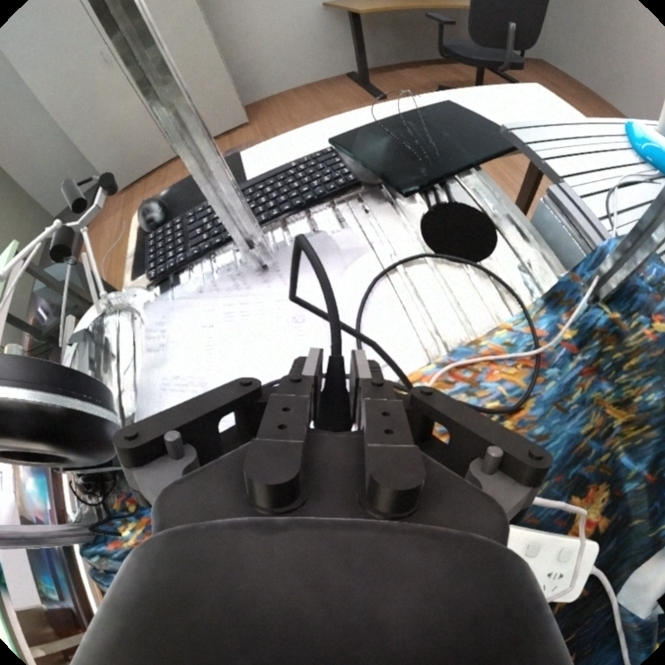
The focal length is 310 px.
**How far does the black power cable at pixel x=331, y=305 lie from the point of view of this shot? Roughly is fine.**
16 cm

**Between the mouse at pixel x=154, y=212 and the keyboard at pixel x=292, y=184, what's the distance? Roughly is fine.**
28 cm

**Of pixel x=540, y=241 and the mouse at pixel x=154, y=212, which sits deeper in the scene?**
the mouse at pixel x=154, y=212

**What is the distance between the camera and the keyboard at pixel x=292, y=184? Roughly is fine.**
46 cm

